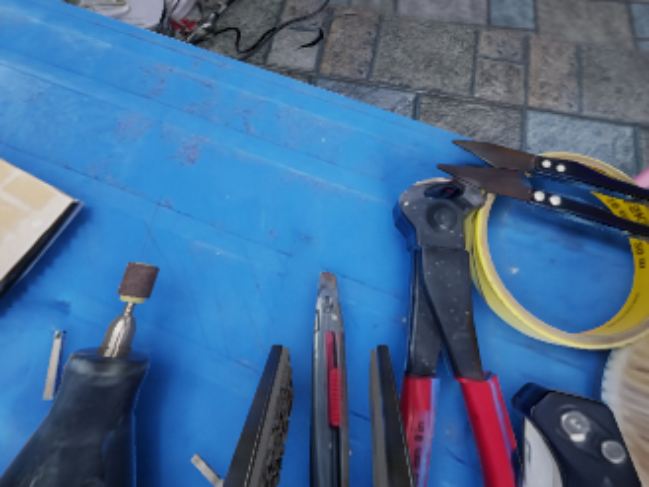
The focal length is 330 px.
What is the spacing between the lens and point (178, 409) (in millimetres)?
158

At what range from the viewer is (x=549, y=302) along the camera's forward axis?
150 mm

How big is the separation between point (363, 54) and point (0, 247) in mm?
786

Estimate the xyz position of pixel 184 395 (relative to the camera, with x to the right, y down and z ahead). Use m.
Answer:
(-0.059, 0.064, 0.159)

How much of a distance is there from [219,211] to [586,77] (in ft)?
3.05

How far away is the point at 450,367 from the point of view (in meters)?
0.14

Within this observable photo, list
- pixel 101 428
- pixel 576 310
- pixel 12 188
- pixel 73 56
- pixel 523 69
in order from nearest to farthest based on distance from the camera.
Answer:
1. pixel 101 428
2. pixel 576 310
3. pixel 12 188
4. pixel 73 56
5. pixel 523 69

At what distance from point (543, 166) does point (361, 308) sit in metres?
0.10

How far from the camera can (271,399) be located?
10.8cm

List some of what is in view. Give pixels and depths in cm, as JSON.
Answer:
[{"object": "white bucket lid", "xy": [143, 4], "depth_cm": 75.4}]

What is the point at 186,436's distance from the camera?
0.16 meters

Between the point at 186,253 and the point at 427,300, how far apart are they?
0.385 ft

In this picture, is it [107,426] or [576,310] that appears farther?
[576,310]

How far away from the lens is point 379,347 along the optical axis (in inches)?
4.78

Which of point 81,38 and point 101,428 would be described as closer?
point 101,428

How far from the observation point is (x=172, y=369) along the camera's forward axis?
6.35 inches

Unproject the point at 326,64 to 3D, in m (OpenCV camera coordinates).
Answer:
(0.012, -0.438, 0.751)

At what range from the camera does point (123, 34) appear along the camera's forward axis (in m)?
0.20
